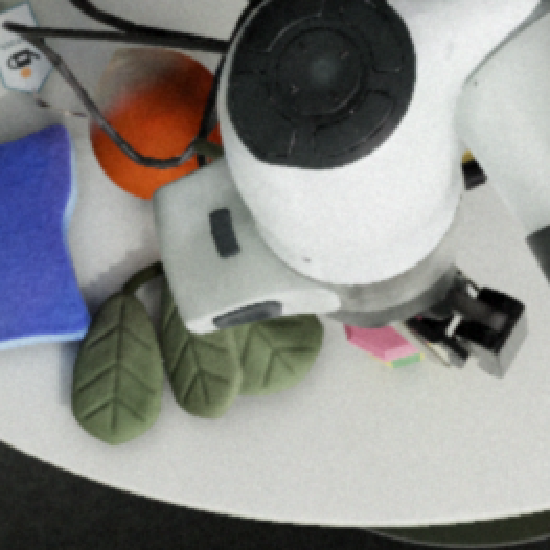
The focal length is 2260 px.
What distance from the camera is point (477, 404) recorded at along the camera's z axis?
3.814 ft

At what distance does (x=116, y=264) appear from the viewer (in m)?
1.21

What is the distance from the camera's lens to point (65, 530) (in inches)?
89.58

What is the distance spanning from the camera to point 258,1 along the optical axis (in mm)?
1022

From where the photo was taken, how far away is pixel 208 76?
3.856 feet

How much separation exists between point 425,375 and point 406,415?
0.91 inches

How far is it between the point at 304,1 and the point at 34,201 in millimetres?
424

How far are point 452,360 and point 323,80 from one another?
340 millimetres

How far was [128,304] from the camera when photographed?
3.908ft

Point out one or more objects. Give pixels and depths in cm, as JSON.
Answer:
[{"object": "stuffed toy radish", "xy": [111, 383], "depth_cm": 118.0}]

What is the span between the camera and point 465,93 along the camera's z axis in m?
0.85

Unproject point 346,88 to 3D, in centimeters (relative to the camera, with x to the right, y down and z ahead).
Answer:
(2.5, -6.5, 79.9)

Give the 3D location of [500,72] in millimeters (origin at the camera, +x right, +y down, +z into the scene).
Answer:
(83, -74, 835)

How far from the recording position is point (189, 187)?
3.140 feet
